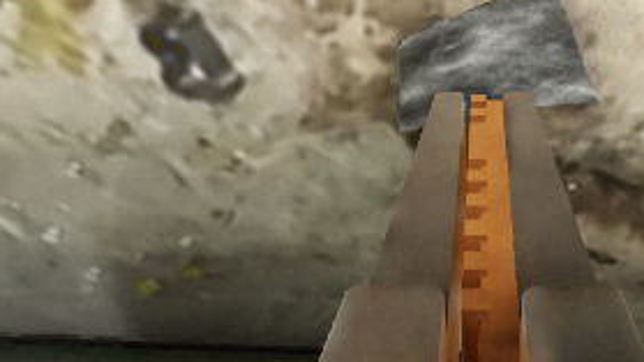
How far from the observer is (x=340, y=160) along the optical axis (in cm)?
12.9

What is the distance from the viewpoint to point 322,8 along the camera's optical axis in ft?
0.353

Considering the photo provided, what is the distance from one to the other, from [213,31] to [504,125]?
0.262 ft

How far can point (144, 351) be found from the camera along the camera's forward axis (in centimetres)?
18.2

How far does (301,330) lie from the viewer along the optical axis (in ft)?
0.560

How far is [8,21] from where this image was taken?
13.1cm

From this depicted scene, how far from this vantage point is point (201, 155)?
140 mm

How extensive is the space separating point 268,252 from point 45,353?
0.253 ft

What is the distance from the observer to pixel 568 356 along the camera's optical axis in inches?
1.06

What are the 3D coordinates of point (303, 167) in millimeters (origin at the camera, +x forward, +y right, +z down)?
(134, -2, -4)

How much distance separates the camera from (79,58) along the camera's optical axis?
13.2cm

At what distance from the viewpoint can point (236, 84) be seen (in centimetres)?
12.5

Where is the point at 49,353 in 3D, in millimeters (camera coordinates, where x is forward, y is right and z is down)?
(188, -72, 48)

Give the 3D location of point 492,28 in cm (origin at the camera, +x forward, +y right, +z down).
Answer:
(9.6, 3.6, -3.2)

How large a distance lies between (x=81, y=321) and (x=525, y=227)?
0.174 meters
